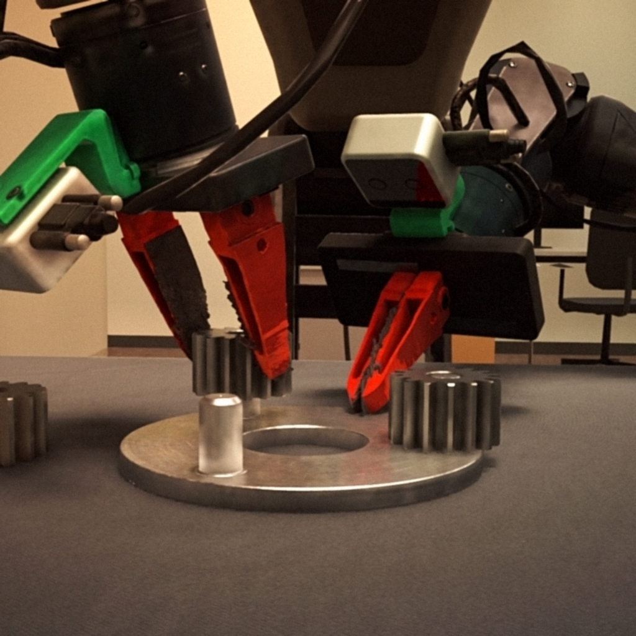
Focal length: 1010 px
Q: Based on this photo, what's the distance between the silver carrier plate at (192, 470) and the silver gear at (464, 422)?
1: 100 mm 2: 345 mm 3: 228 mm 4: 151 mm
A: 1: 100 mm
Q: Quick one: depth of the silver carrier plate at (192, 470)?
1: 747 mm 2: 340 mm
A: 2: 340 mm
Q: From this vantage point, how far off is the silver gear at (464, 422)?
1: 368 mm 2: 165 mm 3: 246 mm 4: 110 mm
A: 1: 368 mm
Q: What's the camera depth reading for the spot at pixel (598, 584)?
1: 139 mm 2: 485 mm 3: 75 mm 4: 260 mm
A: 4: 260 mm
